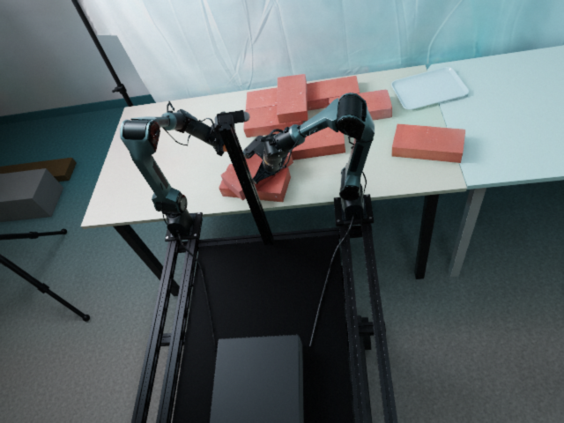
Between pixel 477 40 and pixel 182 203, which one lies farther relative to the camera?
pixel 477 40

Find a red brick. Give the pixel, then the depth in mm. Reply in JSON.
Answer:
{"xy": [290, 85], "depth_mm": 1754}

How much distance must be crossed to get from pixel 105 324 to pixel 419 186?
1724mm

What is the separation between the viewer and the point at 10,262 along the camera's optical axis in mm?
2064

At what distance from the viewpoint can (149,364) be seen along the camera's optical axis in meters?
1.236

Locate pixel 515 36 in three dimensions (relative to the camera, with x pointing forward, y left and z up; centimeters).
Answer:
(176.3, -97.1, 72.6)

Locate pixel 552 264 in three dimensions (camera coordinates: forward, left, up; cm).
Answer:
(197.8, -125.9, -24.8)

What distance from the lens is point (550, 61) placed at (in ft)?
5.595

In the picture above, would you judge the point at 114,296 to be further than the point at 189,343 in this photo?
Yes

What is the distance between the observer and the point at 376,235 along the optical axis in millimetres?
2242

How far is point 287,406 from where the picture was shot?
1.057 metres

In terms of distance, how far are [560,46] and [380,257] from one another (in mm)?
1195

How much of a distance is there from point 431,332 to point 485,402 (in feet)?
1.085

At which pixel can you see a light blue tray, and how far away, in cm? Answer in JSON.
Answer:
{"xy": [429, 87], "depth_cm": 173.7}

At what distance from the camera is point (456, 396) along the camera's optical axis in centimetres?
172.6

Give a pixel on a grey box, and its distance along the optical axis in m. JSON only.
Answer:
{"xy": [23, 200], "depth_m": 2.627}

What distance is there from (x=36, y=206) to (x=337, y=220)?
2.154 m

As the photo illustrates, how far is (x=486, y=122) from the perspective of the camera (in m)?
1.573

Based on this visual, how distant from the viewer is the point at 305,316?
1263 millimetres

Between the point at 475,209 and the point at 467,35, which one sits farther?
the point at 467,35
